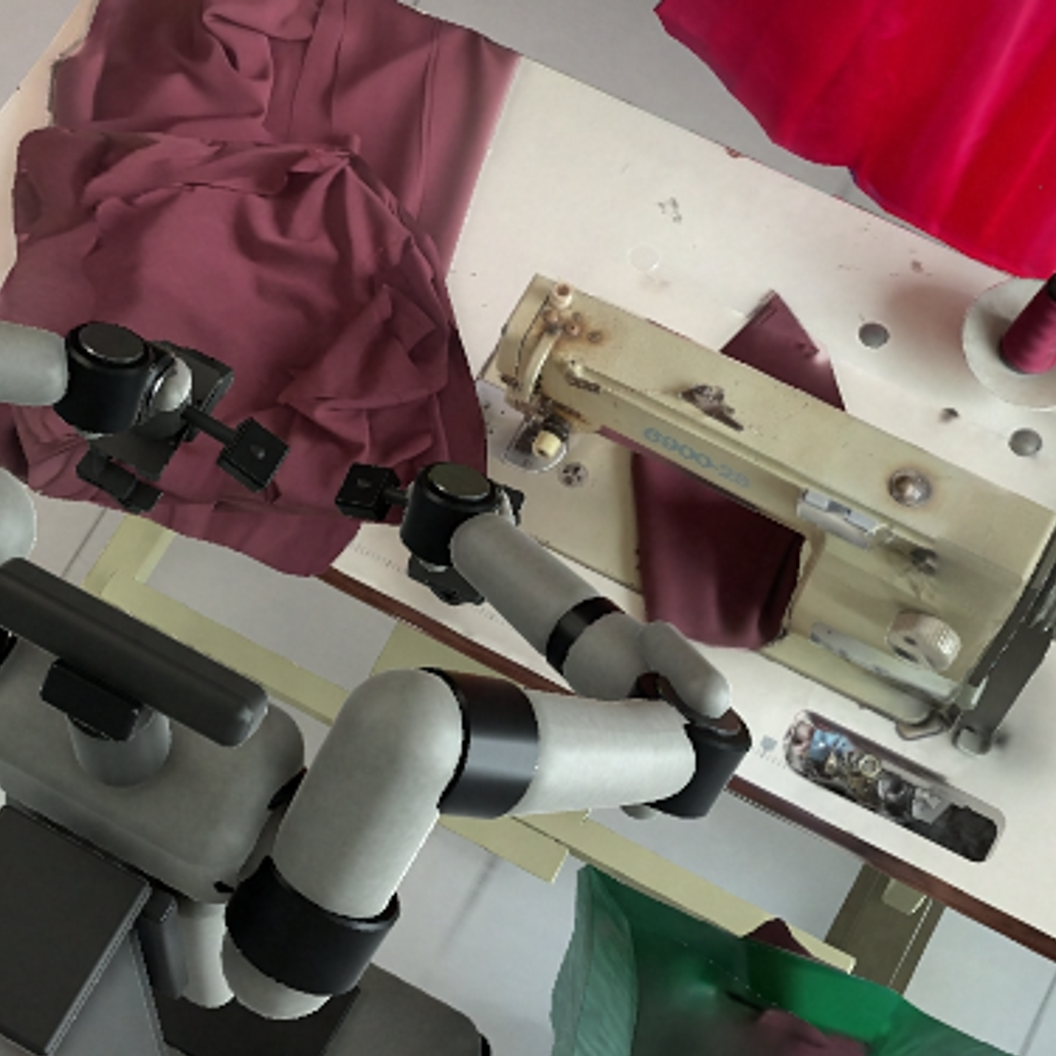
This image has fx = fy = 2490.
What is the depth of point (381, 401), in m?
2.133
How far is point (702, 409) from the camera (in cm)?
192.0
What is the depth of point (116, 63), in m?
2.324
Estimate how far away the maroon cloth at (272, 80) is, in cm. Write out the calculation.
Real size ~ 39.5 cm
Endpoints: (96, 12), (484, 163)
Size in the image = sqrt((484 - 96)**2 + (163 - 12)**2) = 416 px
Depth = focal length * real size / size in the image = 2490 * 39.5 / 416 = 236.4 cm
